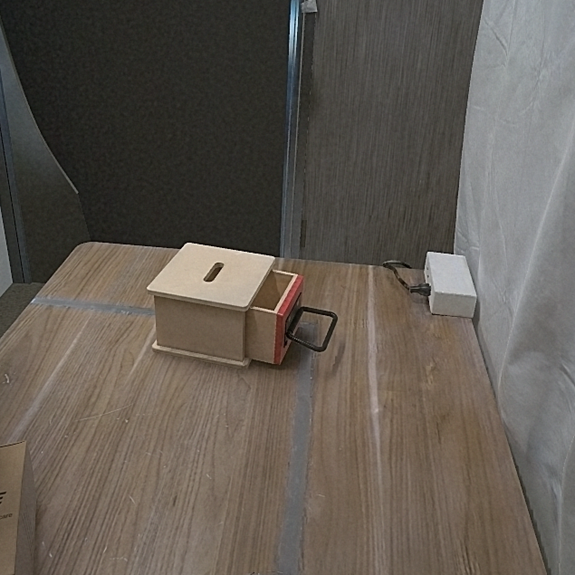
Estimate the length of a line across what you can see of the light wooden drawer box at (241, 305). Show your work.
True size ≈ 18.2 cm
Edges: (231, 367), (250, 252)
Size in pixels = √((250 − 231)² + (367 − 252)²) = 117 px
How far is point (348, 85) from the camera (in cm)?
226.7
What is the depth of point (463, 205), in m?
1.210
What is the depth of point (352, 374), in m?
0.937
